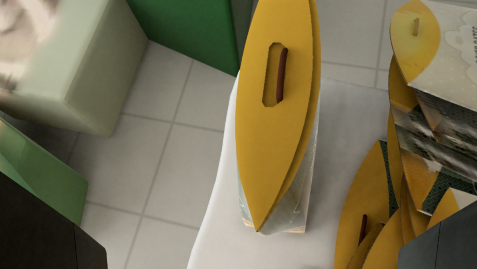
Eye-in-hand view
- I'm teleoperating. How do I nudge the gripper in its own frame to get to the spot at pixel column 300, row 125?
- It's 2.3 cm right, 1.5 cm up and 7.3 cm forward.
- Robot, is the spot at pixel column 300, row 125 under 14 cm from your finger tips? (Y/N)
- Y
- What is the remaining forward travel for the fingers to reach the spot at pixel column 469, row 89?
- Looks like 12.8 cm.
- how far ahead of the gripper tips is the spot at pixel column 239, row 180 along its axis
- The spot at pixel column 239, row 180 is 6.3 cm ahead.
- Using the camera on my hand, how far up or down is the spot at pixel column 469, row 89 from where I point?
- Nudge it 2.7 cm up.
